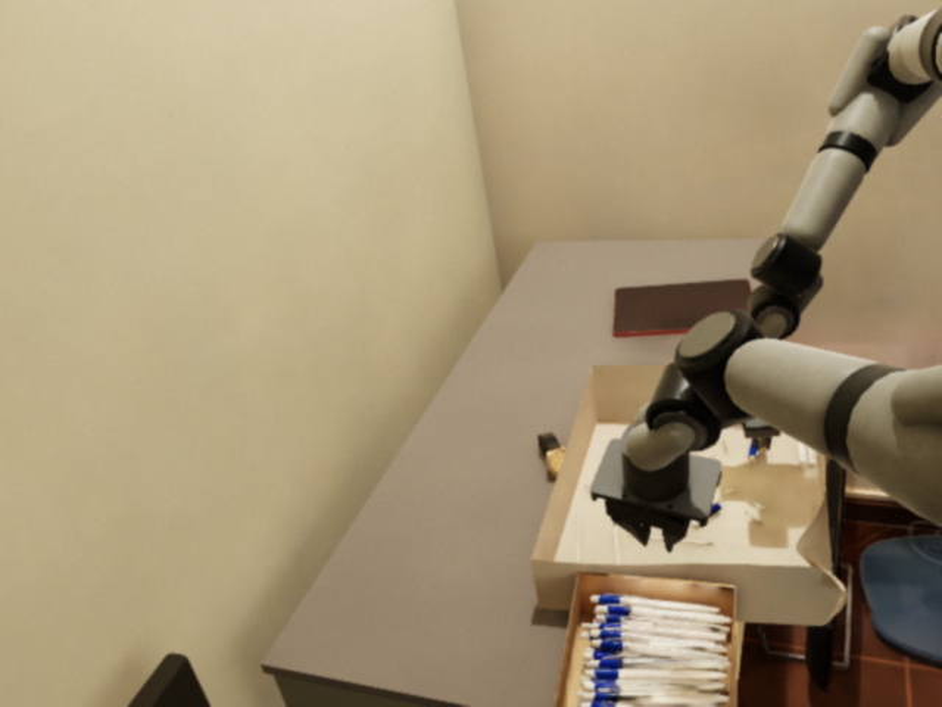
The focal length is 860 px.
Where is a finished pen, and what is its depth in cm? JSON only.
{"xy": [632, 601], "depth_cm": 95.5}
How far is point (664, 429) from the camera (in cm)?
65.8
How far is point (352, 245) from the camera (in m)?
1.391
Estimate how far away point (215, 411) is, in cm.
106.1
